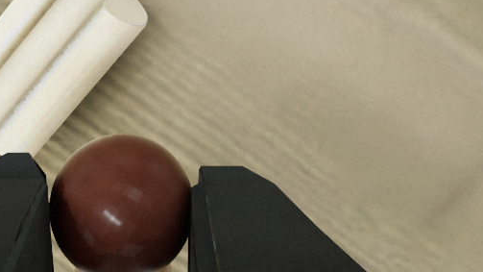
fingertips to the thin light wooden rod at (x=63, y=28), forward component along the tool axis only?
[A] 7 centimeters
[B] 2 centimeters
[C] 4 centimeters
A
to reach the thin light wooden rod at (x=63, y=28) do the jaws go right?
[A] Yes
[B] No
B
